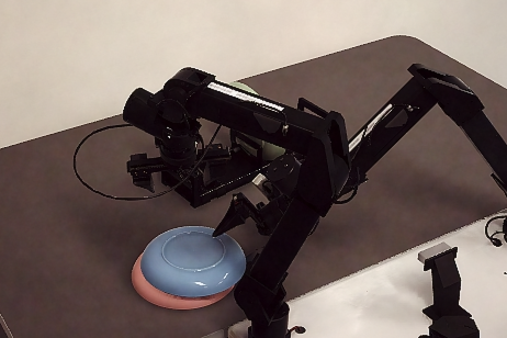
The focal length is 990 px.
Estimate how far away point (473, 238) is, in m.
1.973
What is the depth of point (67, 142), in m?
2.257
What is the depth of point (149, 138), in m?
2.280
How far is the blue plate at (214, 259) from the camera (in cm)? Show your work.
Actual size ≈ 19.3 cm
Edge pixels: (140, 261), (245, 261)
Size in pixels = 245 − 140 = 105 px
Depth = focal length × actual size / size in pixels = 990 × 19.3 / 105 = 182.0 cm
